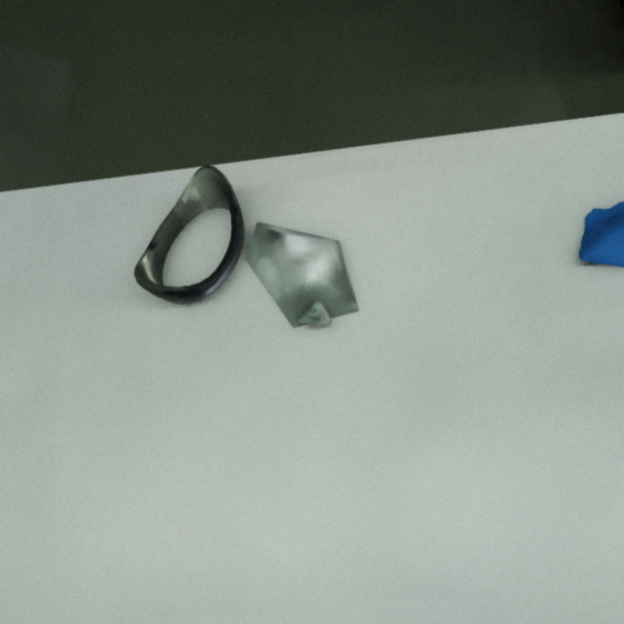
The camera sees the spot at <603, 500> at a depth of 0.681 m.
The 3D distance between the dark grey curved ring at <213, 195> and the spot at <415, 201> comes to 0.271 m.
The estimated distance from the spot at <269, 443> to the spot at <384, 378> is 0.161 m.
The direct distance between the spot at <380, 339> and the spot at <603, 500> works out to 0.305 m.
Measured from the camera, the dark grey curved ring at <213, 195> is 0.835 m away.
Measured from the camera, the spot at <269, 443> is 0.758 m away.
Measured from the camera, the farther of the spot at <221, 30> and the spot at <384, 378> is the spot at <221, 30>.
